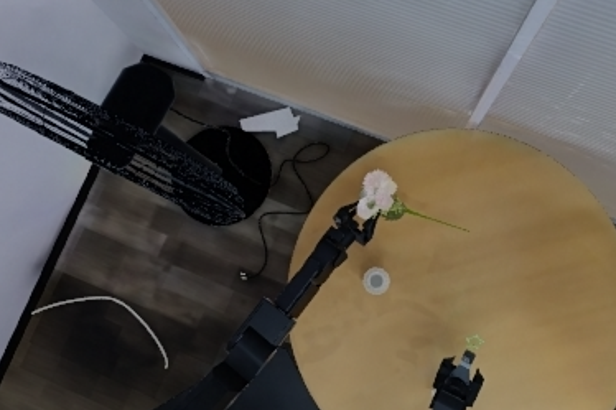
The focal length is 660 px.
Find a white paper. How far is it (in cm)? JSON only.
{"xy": [285, 125], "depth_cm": 278.2}
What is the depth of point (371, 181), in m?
1.81
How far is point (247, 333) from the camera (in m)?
1.67
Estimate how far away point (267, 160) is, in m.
2.75
